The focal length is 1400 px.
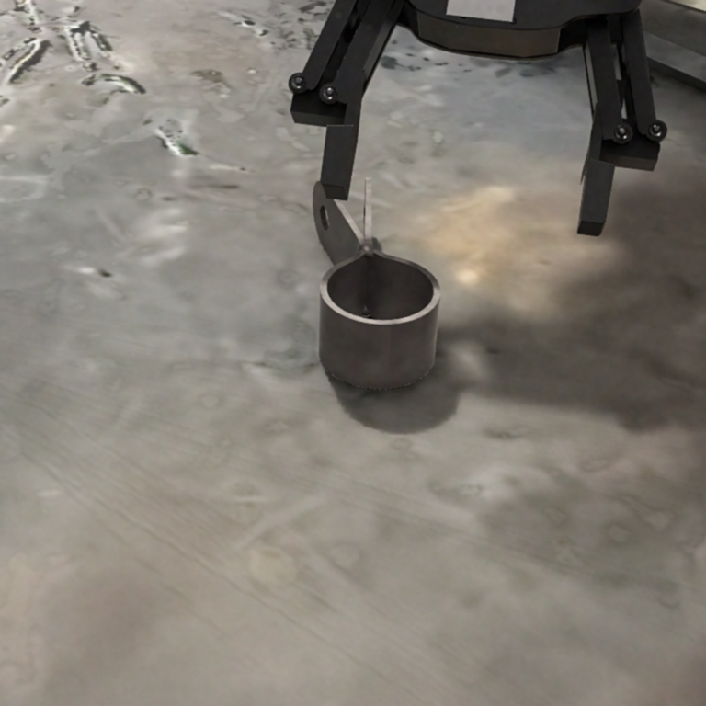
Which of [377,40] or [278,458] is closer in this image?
[278,458]

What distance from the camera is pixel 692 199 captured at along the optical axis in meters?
0.525

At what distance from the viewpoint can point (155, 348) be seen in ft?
1.445

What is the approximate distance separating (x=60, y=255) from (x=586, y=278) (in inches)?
7.13

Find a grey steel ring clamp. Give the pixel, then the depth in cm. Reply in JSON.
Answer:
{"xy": [393, 305], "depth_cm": 44.9}

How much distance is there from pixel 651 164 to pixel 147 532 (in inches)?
7.36

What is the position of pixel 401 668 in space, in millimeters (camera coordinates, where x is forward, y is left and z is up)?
(342, -12, -77)

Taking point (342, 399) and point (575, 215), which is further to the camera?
point (575, 215)

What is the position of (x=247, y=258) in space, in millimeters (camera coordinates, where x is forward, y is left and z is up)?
(483, 36, 33)

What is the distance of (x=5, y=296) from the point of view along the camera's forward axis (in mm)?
460

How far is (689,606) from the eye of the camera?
362 mm

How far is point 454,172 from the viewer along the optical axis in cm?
53.5

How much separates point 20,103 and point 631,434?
293 millimetres

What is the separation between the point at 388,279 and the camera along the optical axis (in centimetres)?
44.4

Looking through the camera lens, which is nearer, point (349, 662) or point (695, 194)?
point (349, 662)

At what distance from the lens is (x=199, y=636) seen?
348 millimetres

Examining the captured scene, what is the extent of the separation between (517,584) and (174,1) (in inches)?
15.13

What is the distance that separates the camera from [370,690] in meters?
0.337
